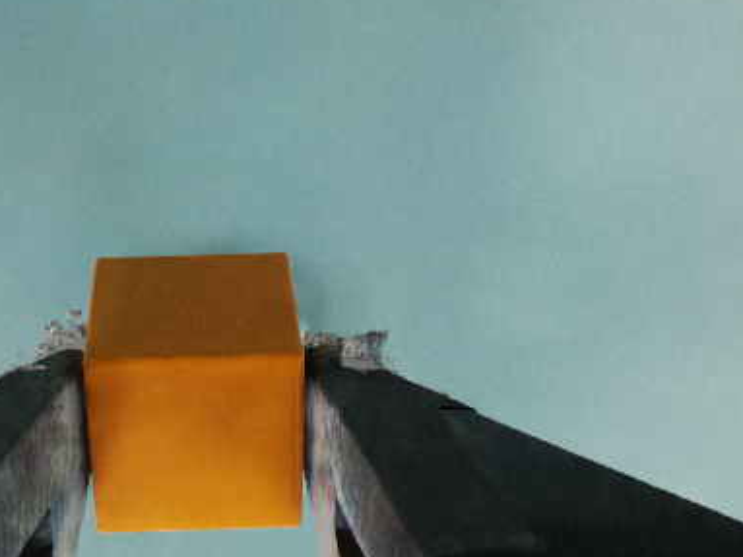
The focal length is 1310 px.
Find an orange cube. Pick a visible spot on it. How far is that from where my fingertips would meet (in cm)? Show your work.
Where the fingertips would meet: pixel (195, 395), depth ≈ 16.2 cm
Orange cube: pixel (183, 387), depth ≈ 14.6 cm
Forward = object depth - fingertip depth = 14.6 - 16.2 = -1.6 cm
Right of the fingertips ≈ -0.1 cm
Down from the fingertips ≈ -0.2 cm
Total distance = √(forward² + right² + down²) = √((-1.6)² + (-0.1)² + (-0.2)²) = 1.6 cm
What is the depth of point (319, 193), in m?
0.354
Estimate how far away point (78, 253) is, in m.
0.363
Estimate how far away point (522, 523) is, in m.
0.096
